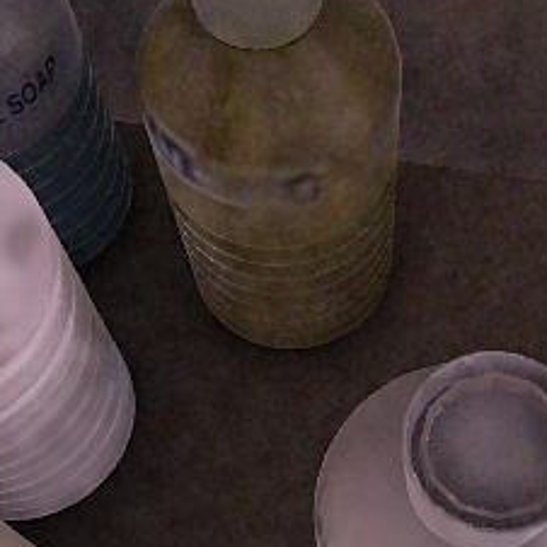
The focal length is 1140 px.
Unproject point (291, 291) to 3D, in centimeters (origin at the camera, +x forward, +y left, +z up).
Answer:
(42.7, -0.7, -0.7)

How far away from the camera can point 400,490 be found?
28.0 centimetres

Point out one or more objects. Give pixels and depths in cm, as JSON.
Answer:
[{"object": "olive bottle", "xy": [315, 124], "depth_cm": 34.7}]

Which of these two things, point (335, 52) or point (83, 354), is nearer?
point (335, 52)

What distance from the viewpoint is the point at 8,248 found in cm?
33.7

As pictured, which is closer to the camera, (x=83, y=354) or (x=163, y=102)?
(x=163, y=102)

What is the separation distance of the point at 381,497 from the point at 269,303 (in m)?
0.162

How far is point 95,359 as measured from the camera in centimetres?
40.6

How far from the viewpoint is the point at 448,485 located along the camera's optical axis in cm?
25.4

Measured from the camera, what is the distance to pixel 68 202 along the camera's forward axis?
1.518 ft

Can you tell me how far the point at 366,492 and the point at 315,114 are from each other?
0.387ft

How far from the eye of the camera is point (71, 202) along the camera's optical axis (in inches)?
18.25

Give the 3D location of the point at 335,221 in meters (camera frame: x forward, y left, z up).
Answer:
(0.386, -0.021, 0.017)

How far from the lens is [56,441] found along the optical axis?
0.405 metres

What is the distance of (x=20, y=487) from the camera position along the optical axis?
41.9 centimetres

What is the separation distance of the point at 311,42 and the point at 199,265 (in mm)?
132

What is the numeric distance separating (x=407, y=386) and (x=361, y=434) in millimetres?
20
